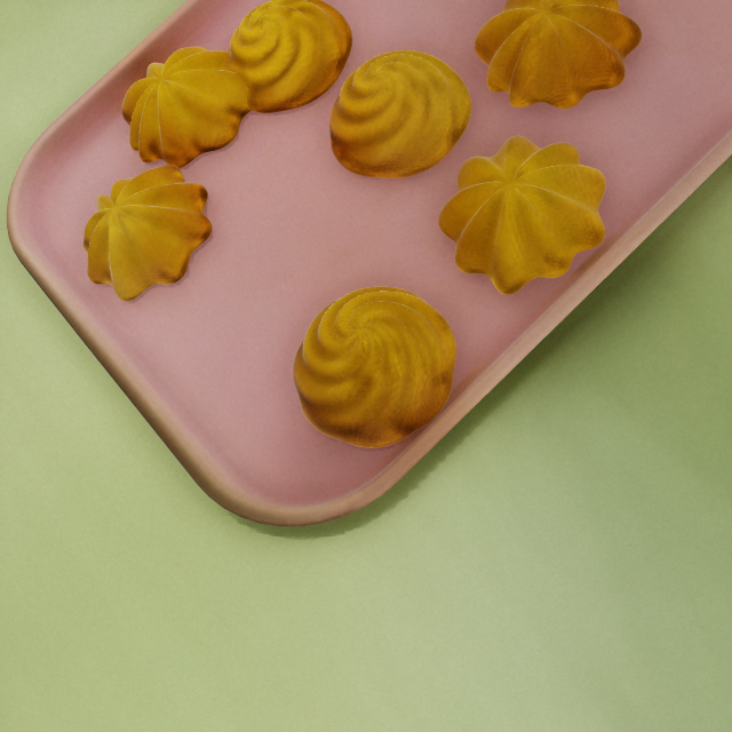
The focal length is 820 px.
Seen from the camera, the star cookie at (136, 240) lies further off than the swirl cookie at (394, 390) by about 3.8 centimeters.
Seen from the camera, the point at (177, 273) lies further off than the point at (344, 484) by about 3.6 centimeters.
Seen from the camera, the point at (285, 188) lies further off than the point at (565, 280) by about 3.6 centimeters.
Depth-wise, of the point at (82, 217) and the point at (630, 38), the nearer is the point at (630, 38).
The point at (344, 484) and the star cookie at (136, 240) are 9.5 centimeters apart.
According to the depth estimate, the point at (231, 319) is 23.1 centimeters from the camera.
